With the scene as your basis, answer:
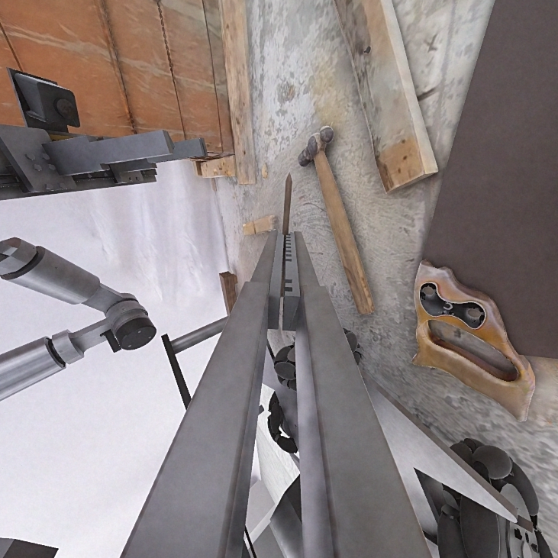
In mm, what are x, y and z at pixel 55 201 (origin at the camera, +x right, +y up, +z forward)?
(-682, 241, 574)

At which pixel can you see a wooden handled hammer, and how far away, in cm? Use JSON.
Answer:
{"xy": [343, 225], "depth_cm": 33.5}

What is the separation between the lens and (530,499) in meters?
0.244

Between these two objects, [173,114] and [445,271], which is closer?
[445,271]

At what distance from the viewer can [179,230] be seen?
2.637 ft

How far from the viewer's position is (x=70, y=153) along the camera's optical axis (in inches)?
5.05

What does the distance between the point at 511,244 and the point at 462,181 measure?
0.084 m

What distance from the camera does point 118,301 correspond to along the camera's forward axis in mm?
406

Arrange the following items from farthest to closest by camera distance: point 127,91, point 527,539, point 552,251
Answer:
point 127,91, point 527,539, point 552,251

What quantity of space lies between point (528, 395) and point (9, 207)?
1.128 meters

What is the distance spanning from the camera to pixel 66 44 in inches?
11.71

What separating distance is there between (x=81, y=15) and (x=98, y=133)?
0.532 feet

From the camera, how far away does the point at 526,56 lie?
0.161 meters

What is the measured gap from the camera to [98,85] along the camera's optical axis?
1.090 feet

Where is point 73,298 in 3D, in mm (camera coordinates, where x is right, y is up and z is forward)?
(-348, -32, 325)

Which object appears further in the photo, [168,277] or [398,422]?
[168,277]

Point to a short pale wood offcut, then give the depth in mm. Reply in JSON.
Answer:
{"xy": [253, 229], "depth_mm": 580}

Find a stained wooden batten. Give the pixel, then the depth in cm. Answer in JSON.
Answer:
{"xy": [391, 103], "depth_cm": 21.6}

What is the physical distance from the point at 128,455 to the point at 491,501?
156.0 cm

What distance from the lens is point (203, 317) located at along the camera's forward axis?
3.407 ft

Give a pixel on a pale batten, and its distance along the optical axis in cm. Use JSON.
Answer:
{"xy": [212, 169], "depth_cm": 63.6}
